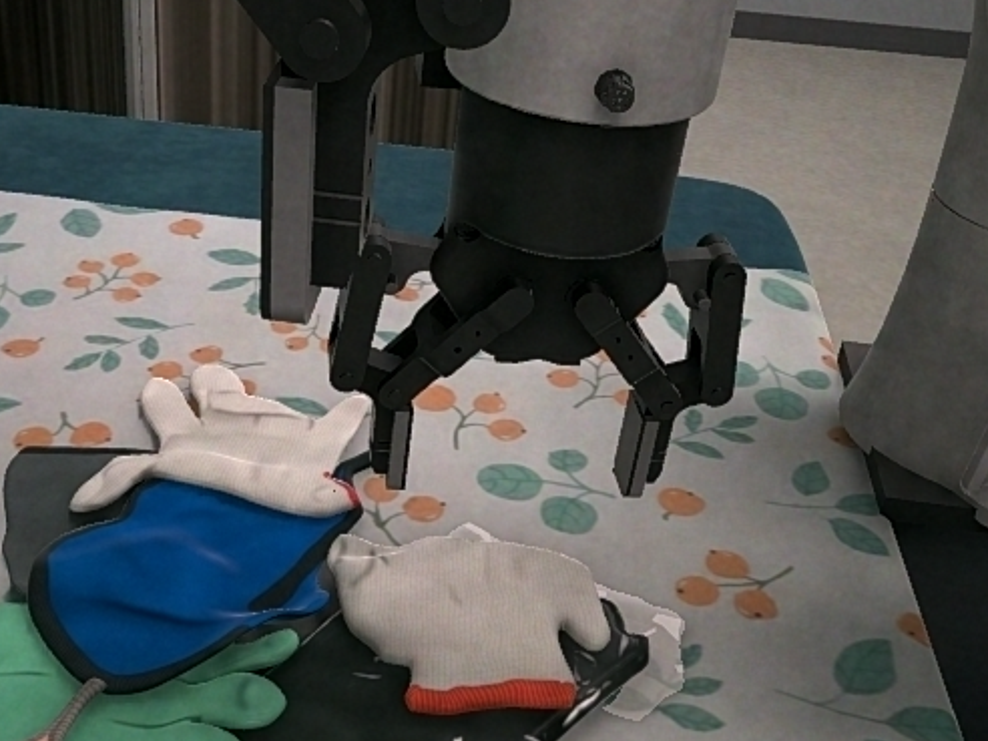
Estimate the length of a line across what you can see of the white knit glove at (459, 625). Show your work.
Real span ≈ 11.2 cm
Edges: (347, 623), (610, 628)
Span in the image = √((610 - 347)² + (628 - 623)²) = 263 px
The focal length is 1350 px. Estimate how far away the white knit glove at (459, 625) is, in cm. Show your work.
Distance = focal length · real span / span in the image = 1350 · 11.2 / 263 = 57.5 cm
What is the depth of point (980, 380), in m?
0.682
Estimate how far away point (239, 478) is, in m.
0.660
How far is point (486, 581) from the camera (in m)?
0.596
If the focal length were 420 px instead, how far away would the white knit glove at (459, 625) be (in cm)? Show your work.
Distance = focal length · real span / span in the image = 420 · 11.2 / 263 = 17.9 cm
